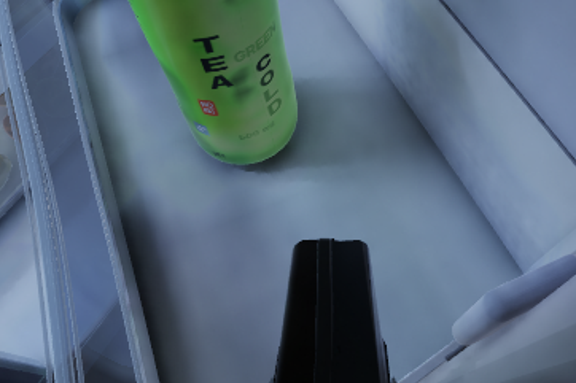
In the comparison of the surface at x=341, y=188 and the surface at x=360, y=48, the gripper's nearest is the surface at x=341, y=188.
